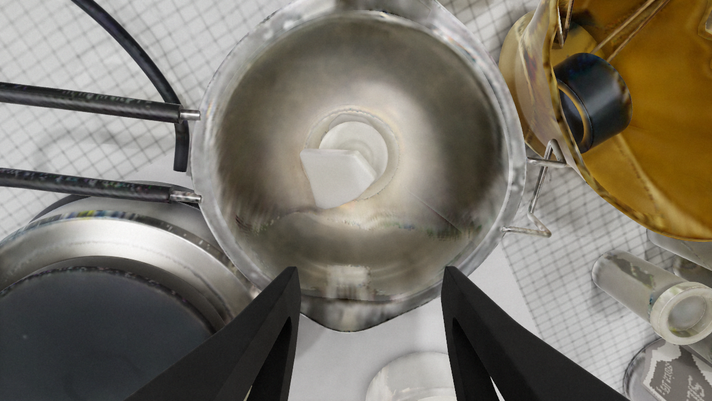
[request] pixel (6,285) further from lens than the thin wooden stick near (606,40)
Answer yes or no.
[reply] no
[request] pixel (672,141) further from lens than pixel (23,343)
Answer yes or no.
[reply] yes
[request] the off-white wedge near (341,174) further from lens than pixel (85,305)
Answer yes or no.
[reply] yes
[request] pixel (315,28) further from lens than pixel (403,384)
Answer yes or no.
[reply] no
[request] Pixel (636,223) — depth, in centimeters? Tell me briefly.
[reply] About 22 centimetres from the camera.
